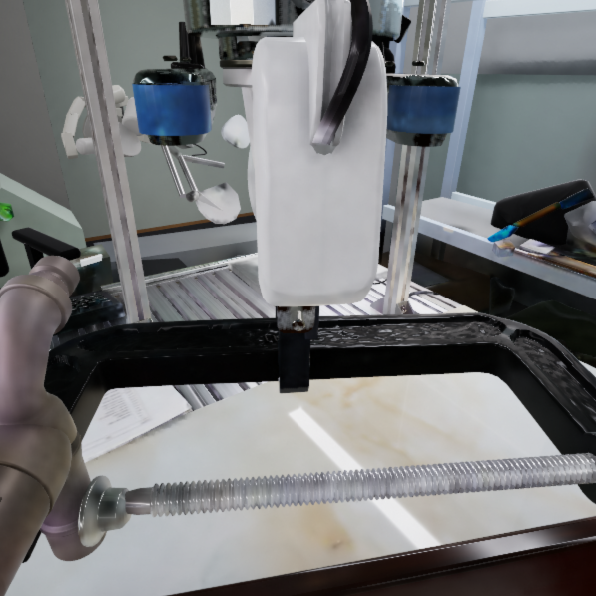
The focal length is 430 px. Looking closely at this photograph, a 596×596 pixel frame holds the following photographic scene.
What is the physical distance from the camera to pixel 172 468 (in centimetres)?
46.8

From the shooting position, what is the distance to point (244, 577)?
0.37 metres

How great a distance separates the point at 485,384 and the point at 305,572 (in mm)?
500

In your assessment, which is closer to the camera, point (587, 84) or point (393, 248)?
point (393, 248)

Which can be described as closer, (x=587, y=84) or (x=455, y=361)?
(x=455, y=361)

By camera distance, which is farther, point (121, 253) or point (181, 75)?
point (121, 253)

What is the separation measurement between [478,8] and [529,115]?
464 mm

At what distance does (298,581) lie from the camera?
0.566 feet

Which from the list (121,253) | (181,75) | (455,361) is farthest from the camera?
(121,253)

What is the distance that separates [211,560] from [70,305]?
1.070 feet

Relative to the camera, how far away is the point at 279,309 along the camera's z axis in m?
0.20

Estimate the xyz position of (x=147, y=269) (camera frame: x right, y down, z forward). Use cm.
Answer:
(-66.6, -12.8, 191.4)

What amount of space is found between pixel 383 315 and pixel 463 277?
6.038 ft

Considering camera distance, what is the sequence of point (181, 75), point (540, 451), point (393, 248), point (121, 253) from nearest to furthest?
point (181, 75) < point (540, 451) < point (121, 253) < point (393, 248)

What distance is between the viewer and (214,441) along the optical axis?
503 millimetres

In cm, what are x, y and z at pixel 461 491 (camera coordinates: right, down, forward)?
(6.3, 7.5, 16.7)

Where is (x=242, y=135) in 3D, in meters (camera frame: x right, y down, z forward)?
(-0.110, -0.322, 0.855)

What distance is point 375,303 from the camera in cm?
78.8

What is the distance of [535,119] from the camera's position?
174.3 centimetres

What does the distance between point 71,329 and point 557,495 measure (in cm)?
70.5

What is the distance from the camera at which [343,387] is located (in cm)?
59.3

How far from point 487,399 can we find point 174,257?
5.936 feet

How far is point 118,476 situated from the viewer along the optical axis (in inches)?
18.02
